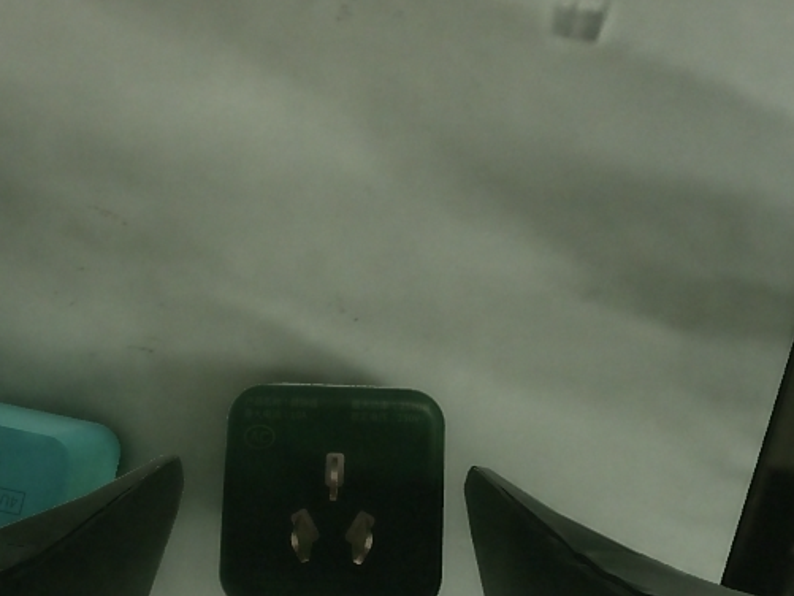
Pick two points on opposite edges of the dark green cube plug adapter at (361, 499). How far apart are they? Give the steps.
Actual size ≈ 5.6 cm
Edge pixels: (223, 495), (443, 502)
Size in the image = √((443 − 223)² + (502 − 495)²) = 220 px
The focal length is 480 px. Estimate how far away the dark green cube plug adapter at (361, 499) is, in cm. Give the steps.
Distance from the camera = focal length × actual size ÷ size in the image = 480 × 5.6 ÷ 220 = 12.2 cm
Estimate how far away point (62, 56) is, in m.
0.188
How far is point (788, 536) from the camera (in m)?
0.179
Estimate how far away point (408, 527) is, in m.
0.121
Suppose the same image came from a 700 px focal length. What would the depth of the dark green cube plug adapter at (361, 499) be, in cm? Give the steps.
Distance from the camera = focal length × actual size ÷ size in the image = 700 × 5.6 ÷ 220 = 17.8 cm
